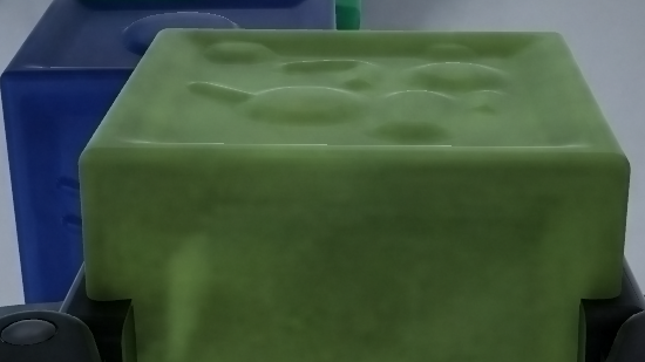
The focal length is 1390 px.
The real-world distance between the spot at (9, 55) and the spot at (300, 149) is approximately 263 mm.
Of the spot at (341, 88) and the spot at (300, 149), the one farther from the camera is the spot at (341, 88).
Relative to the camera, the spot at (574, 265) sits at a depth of 138 mm.
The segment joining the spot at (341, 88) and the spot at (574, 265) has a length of 39 mm.
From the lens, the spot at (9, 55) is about 384 mm away.
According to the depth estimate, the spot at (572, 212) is 136 mm from the camera.
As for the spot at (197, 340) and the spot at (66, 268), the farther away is the spot at (66, 268).
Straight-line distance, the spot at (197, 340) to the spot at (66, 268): 99 mm.
